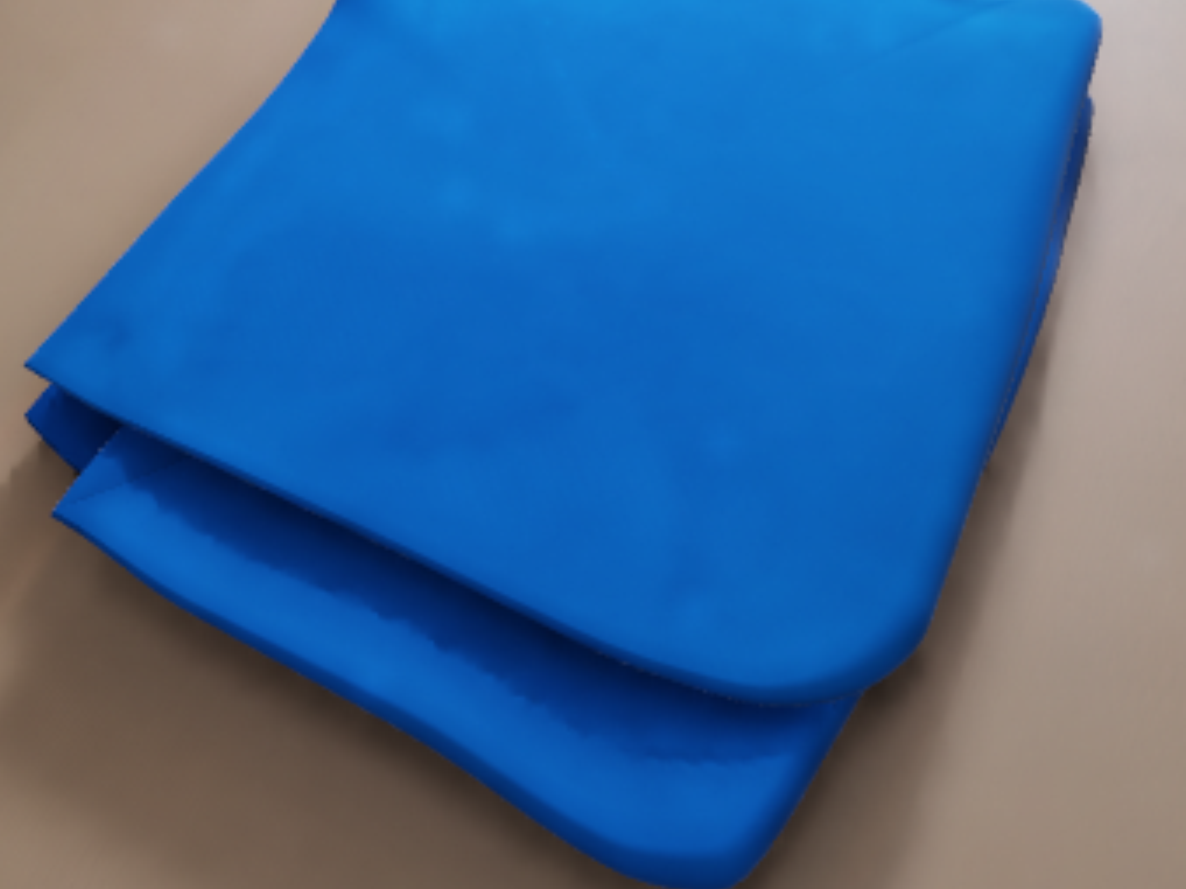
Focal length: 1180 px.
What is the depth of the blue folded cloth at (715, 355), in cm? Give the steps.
Real size ≈ 18.2 cm
Edges: (276, 87), (968, 509)
Apparent size = √((968 − 276)² + (509 − 87)²) = 811 px
Depth = focal length × real size ÷ apparent size = 1180 × 18.2 ÷ 811 = 26.5 cm
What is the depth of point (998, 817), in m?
0.209
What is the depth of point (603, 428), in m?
0.230
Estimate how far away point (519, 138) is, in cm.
26.9
